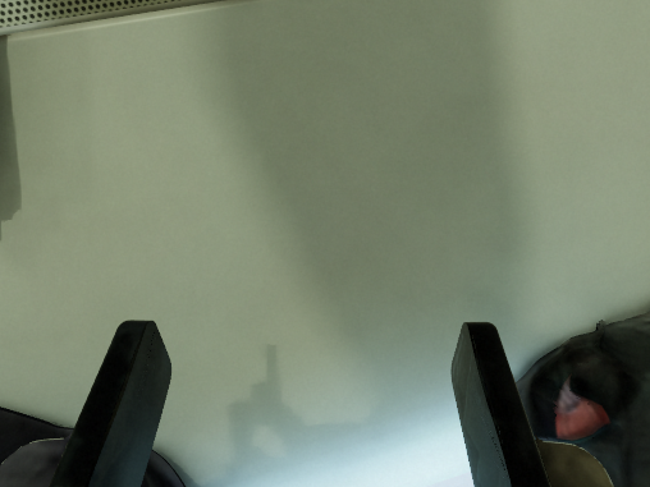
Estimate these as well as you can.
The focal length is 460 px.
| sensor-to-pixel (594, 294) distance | 36.9 centimeters |
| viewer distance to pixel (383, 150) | 26.1 centimeters |
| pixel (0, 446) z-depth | 28.2 centimeters |
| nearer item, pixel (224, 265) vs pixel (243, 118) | pixel (243, 118) |
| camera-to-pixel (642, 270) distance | 36.9 centimeters |
